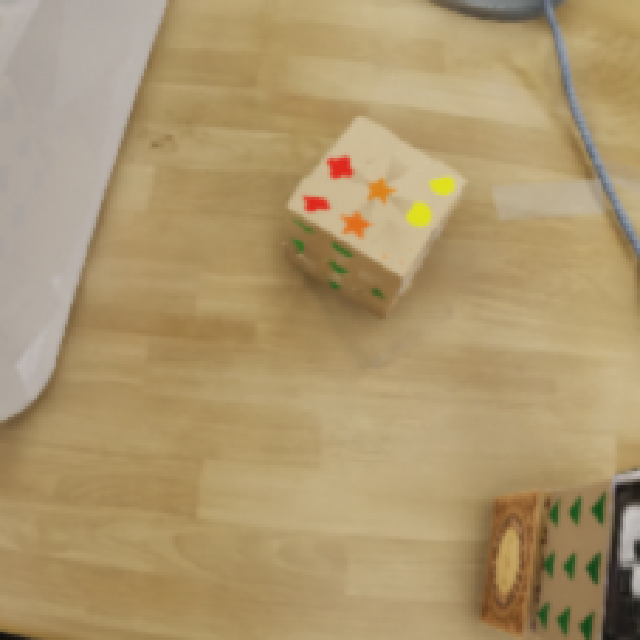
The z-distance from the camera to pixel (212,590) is 0.275 m.
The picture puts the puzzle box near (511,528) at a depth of 0.261 m.
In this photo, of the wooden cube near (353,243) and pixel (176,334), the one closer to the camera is the wooden cube near (353,243).
